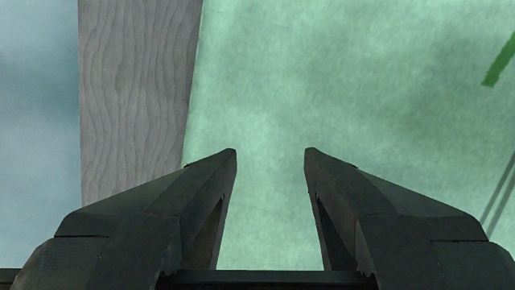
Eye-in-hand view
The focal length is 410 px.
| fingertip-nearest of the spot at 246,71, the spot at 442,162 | the spot at 246,71 |
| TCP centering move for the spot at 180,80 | left: 4.0 cm, up: 2.0 cm |
